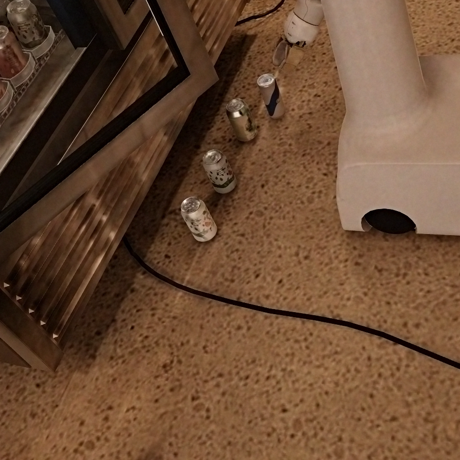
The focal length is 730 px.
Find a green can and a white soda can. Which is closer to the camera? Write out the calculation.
Green can: at (235, 116), depth ≈ 205.1 cm
White soda can: at (194, 205), depth ≈ 185.5 cm
Comparison: 185.5 < 205.1
Closer to the camera: white soda can
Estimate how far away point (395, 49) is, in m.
1.459
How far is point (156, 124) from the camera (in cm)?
152.5
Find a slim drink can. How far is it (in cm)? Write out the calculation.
Location: (273, 106)
Endpoints: (263, 74), (279, 118)
Span in pixels = √((279 − 263)² + (118 − 74)²) = 47 px
True span ≈ 14.0 cm
Distance = focal length × true span / span in pixels = 730 × 14.0 / 47 = 217.4 cm
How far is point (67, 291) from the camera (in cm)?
163.8
